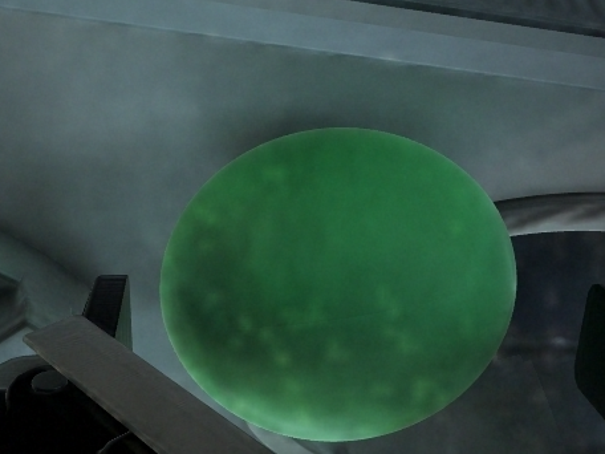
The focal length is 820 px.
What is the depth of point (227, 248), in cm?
14.7
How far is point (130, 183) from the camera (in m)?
0.191
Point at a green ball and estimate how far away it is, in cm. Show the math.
Position in the image: (303, 288)
Endpoints: (160, 284), (515, 284)
Apparent size = 515 - 160 = 355 px
Actual size ≈ 6.6 cm
Depth = focal length * actual size / apparent size = 820 * 6.6 / 355 = 15.2 cm
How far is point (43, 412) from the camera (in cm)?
10.5
